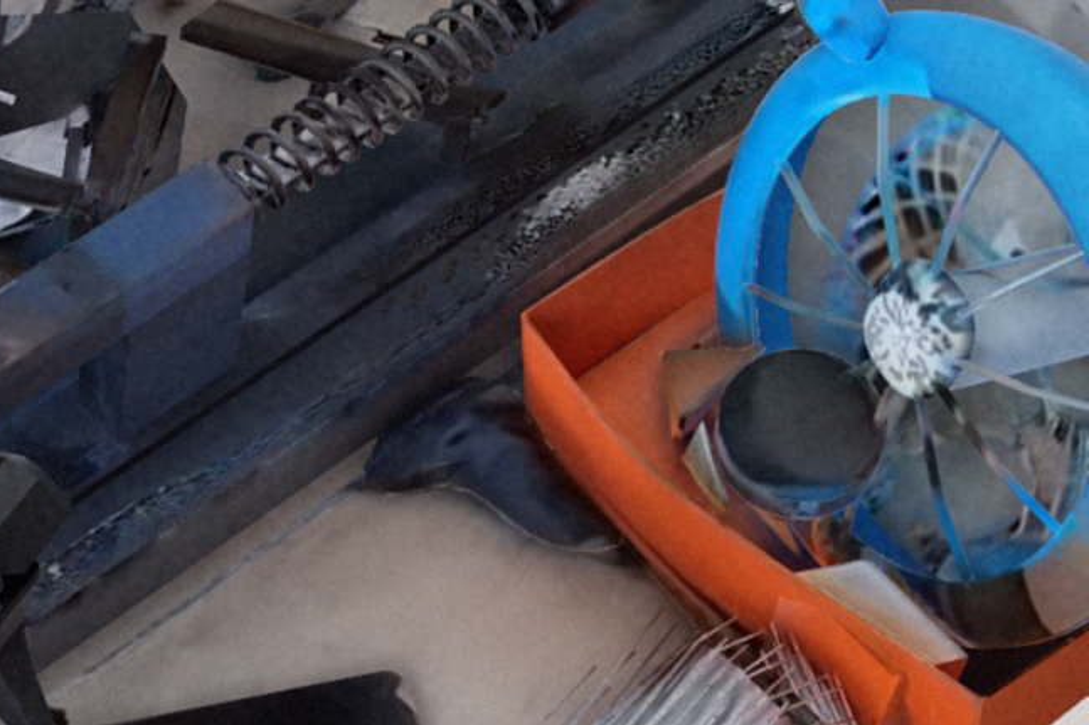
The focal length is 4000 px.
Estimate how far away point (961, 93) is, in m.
1.458
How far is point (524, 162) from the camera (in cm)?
164.6
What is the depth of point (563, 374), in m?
1.554
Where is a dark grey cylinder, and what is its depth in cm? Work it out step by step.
Location: (786, 451)
Edges: (772, 514), (827, 351)
Size in pixels = √((827 − 772)² + (514 − 351)²) = 172 px
True size ≈ 6.7 cm
Depth = focal length × true size / size in pixels = 4000 × 6.7 / 172 = 155.8 cm
